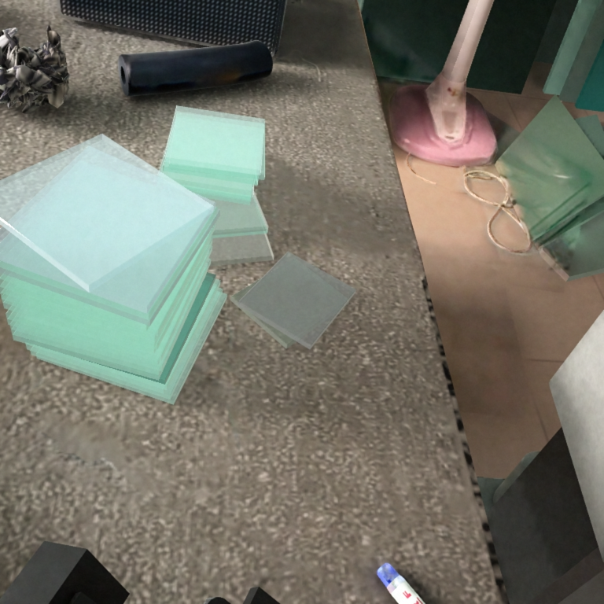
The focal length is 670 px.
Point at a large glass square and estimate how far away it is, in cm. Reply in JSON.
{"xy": [116, 199], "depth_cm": 38.3}
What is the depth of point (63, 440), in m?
0.390
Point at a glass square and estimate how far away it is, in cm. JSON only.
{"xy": [239, 134], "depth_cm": 51.8}
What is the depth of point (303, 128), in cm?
64.9
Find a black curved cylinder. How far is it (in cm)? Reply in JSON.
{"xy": [138, 72], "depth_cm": 61.0}
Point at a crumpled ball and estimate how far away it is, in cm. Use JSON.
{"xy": [31, 71], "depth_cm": 54.9}
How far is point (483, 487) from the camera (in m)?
1.030
